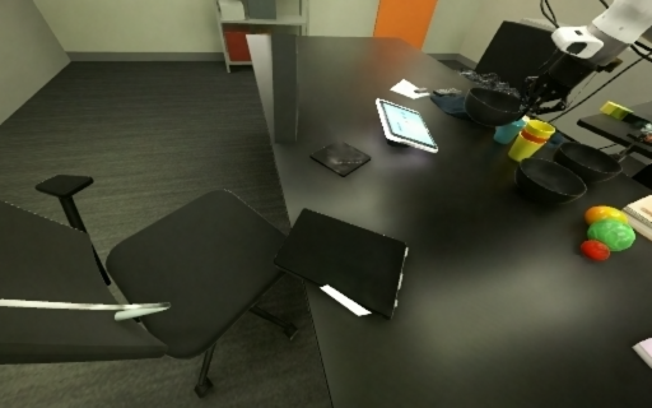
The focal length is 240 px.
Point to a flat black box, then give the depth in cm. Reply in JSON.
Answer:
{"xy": [343, 270], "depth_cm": 47.5}

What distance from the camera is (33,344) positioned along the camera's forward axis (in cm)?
31.2

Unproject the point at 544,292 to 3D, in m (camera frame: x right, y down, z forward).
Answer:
(0.465, 0.189, 0.507)

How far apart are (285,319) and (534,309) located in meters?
0.931

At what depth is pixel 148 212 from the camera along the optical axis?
1.448 m

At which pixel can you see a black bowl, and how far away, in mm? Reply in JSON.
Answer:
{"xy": [487, 114], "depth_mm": 677}

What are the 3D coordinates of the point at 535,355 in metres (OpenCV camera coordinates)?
(0.373, 0.269, 0.424)

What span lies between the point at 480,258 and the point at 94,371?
1410 mm

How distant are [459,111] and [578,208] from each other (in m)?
0.542

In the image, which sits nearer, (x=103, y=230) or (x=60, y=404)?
(x=60, y=404)

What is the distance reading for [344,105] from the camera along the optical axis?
1022mm

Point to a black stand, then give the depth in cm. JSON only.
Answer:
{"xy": [285, 41], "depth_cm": 67.7}

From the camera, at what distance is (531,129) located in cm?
75.9

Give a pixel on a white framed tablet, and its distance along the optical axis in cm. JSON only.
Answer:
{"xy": [413, 128], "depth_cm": 83.4}

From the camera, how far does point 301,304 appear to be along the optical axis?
1160 mm

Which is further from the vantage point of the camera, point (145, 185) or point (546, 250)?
point (145, 185)

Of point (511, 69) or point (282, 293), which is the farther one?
point (511, 69)

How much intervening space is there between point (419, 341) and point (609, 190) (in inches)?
34.48

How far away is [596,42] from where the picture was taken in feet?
1.604

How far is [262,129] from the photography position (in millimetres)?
2173

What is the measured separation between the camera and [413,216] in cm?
62.3
